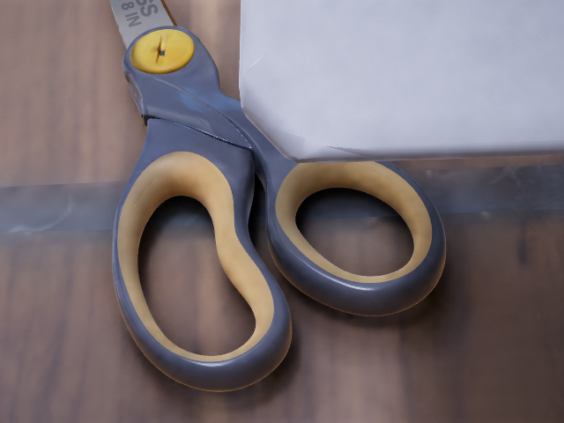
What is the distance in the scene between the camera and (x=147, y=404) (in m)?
0.423

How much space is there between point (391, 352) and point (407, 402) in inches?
0.59

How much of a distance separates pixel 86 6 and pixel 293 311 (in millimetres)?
123

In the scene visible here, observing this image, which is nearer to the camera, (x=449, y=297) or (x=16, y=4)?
(x=449, y=297)

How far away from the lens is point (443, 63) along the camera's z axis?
0.839 ft

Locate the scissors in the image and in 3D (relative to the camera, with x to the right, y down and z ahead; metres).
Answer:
[187,87], at (-0.026, -0.034, 0.465)

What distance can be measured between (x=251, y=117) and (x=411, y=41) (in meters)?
0.027

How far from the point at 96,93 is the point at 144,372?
93 mm

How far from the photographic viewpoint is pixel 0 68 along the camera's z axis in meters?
0.490

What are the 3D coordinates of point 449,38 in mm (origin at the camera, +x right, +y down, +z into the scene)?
(25, -26, 255)

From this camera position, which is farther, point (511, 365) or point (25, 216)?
point (25, 216)

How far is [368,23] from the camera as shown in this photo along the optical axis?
0.254 meters

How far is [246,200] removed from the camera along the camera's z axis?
442 millimetres

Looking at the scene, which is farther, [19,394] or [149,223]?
[149,223]

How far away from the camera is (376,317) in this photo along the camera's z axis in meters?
0.437

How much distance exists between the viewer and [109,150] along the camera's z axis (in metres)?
0.471

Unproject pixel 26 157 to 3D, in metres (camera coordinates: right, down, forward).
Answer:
(-0.070, -0.015, 0.470)

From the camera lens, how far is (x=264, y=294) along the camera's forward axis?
1.379 ft
